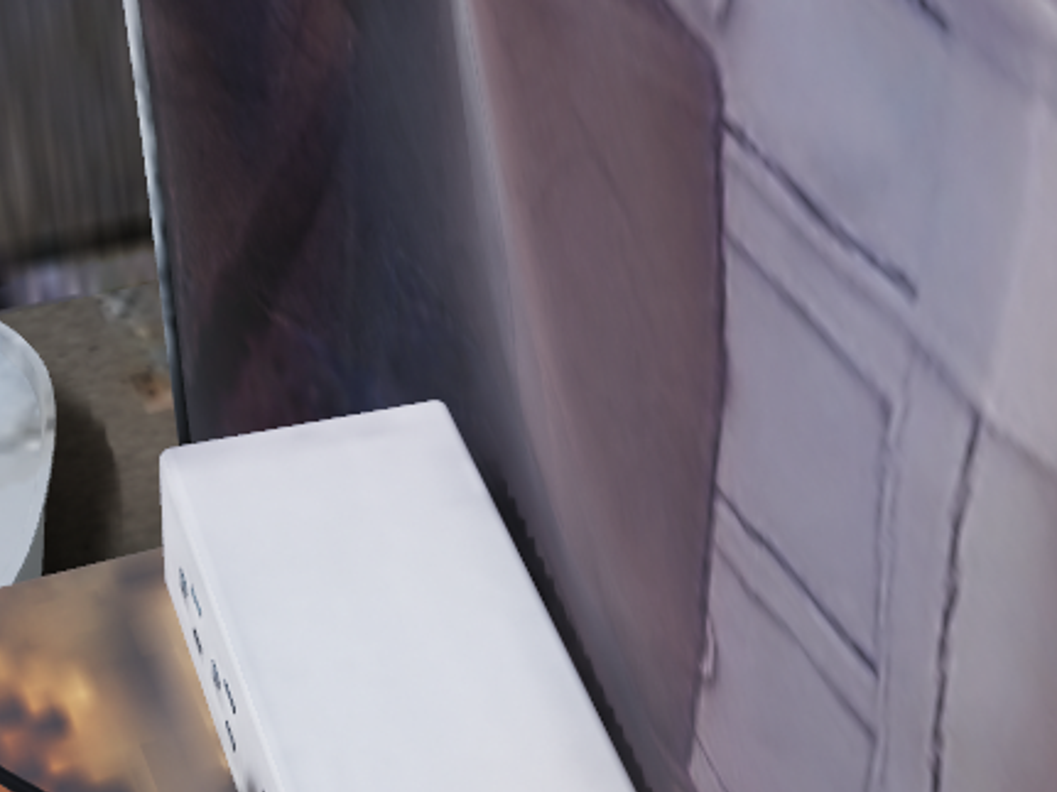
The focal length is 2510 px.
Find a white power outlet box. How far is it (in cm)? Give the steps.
Location: (423, 609)
Opposite edges: (228, 764), (566, 648)
Apparent span = √((566 − 228)² + (764 − 648)²) = 357 px
True span ≈ 7.9 cm
Distance = focal length × true span ÷ apparent span = 2510 × 7.9 ÷ 357 = 55.5 cm
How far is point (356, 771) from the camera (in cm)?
51.2
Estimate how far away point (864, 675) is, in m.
0.397
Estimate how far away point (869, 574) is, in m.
0.383
